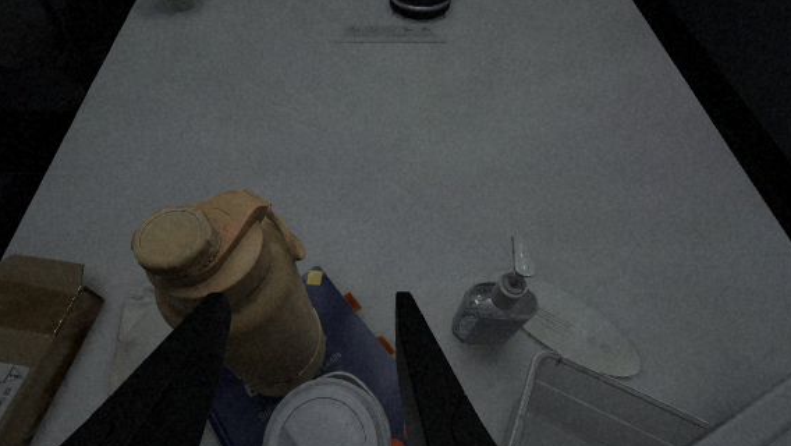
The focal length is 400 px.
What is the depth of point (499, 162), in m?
0.639
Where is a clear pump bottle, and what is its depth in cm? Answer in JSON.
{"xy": [483, 314], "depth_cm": 39.4}
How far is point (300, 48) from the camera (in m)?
0.804
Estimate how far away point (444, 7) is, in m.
0.854
